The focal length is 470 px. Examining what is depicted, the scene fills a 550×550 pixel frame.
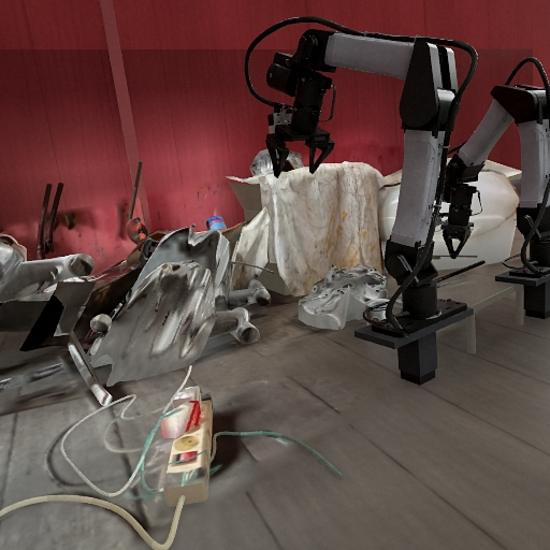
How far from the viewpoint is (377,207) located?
5.292 feet

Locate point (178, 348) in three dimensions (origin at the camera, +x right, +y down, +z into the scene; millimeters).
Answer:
(-220, 169, 1066)

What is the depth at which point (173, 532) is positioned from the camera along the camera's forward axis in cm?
56.2

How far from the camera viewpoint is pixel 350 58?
81.7 centimetres

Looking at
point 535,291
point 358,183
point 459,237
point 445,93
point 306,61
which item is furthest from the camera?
point 358,183

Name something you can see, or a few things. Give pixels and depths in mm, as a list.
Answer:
- cream extension cord [138, 527]: 576 mm
- grey crankcase [343, 284]: 1358 mm
- cream power strip [192, 456]: 675 mm

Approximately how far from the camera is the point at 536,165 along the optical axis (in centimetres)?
105.9

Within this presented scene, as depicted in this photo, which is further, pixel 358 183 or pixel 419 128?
pixel 358 183

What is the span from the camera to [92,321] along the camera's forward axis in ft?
3.40

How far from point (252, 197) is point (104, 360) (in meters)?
0.78

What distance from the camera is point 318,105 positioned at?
0.91 metres

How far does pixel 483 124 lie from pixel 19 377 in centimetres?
123.9

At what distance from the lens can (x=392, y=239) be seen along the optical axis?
0.84 meters

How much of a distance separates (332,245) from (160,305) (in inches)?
28.48

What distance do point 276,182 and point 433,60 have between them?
2.547 feet

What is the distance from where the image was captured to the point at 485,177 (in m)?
1.59

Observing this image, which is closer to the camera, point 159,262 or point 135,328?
point 135,328

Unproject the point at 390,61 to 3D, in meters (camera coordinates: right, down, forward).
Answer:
(0.191, -0.352, 0.769)
